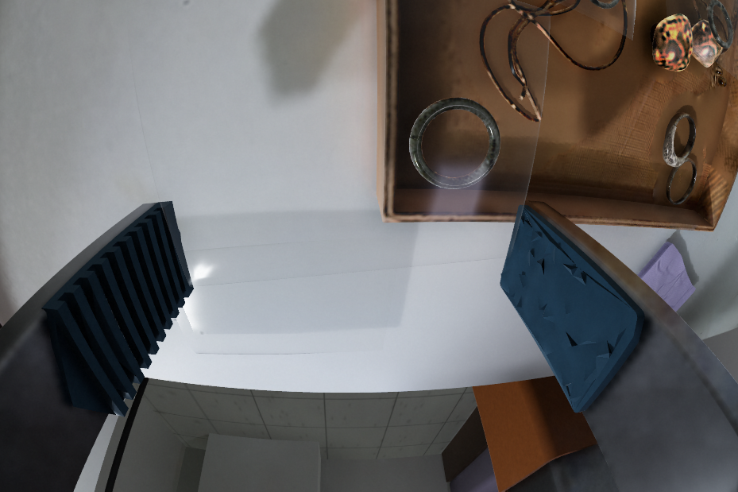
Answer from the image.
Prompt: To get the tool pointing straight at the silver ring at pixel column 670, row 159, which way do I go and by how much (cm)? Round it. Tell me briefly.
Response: Move 12 cm right and 3 cm up.

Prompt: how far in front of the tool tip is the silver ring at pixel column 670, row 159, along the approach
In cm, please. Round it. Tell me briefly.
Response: Still 2 cm.

